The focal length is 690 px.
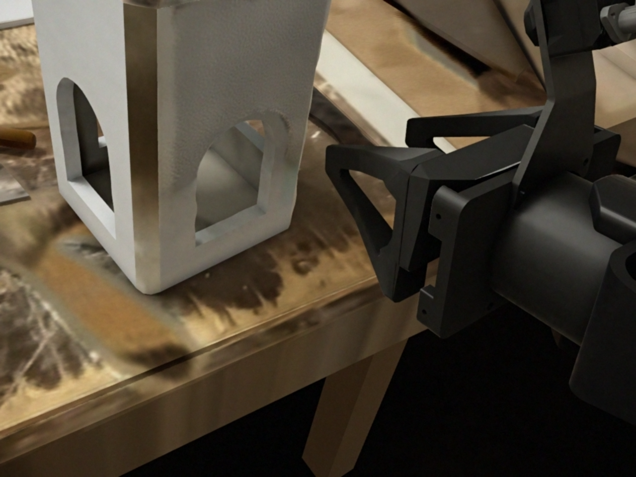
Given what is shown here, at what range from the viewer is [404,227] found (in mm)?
269

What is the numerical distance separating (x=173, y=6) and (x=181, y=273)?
148 mm

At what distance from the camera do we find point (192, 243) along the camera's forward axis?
1.135ft

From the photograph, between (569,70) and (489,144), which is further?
(489,144)

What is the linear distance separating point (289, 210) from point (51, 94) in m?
0.138

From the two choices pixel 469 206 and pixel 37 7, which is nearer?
pixel 469 206

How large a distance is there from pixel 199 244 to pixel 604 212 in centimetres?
19.7

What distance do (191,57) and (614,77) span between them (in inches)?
11.26

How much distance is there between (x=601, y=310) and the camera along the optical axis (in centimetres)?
22.4

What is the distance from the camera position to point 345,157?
0.312m

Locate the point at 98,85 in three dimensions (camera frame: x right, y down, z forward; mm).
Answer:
(-92, -64, 289)

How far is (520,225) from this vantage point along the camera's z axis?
10.08 inches

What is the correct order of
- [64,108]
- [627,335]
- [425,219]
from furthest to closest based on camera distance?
[64,108] > [425,219] > [627,335]

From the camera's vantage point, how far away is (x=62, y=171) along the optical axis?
37.2cm

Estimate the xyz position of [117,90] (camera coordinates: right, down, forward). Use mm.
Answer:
(-81, -59, 276)

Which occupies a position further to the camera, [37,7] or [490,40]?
[490,40]

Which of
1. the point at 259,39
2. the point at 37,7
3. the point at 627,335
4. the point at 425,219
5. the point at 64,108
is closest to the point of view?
the point at 627,335

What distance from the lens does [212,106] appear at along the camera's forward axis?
11.57 inches

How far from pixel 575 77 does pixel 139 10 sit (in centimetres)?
15.7

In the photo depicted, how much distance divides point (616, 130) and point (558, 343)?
179 millimetres

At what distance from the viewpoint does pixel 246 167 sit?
411 millimetres

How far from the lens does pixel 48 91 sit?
0.340 m

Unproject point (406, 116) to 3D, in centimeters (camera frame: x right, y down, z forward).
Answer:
(6.4, -9.0, 50.2)
